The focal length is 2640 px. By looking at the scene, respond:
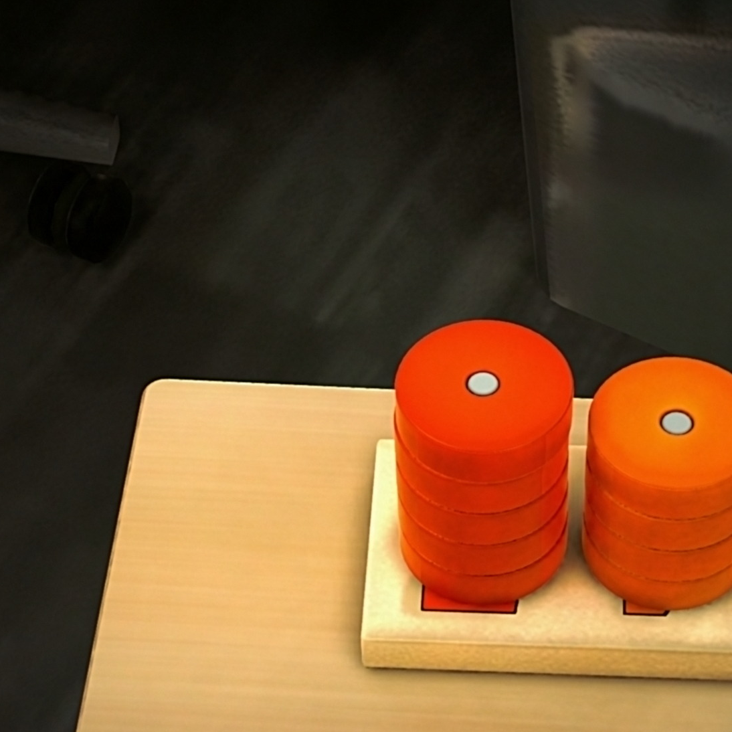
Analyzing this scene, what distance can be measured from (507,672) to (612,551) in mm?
37

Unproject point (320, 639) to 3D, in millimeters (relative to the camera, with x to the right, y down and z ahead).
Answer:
(-10, 61, 588)

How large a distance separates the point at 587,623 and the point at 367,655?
1.91 inches

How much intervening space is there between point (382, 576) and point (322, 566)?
0.022 meters

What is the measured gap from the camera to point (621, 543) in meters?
0.564

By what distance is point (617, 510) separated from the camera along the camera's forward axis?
557 mm

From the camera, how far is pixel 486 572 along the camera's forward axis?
569mm

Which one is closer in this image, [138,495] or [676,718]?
[676,718]

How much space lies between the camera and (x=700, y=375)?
565 mm

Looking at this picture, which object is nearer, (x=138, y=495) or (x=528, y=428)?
(x=528, y=428)

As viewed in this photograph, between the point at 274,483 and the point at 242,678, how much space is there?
0.056 meters

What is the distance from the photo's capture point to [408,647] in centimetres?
57.4

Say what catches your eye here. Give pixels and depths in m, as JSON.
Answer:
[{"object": "orange toy discs", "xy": [707, 588], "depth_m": 0.572}, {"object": "red disc", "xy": [512, 424], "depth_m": 0.544}]

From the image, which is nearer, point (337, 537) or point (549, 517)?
point (549, 517)

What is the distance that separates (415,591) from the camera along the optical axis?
0.581 m

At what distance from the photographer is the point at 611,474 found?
0.551 meters

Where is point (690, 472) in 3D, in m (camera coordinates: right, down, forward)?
(0.067, 0.022, 0.547)

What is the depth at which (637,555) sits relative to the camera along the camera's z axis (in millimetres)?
564
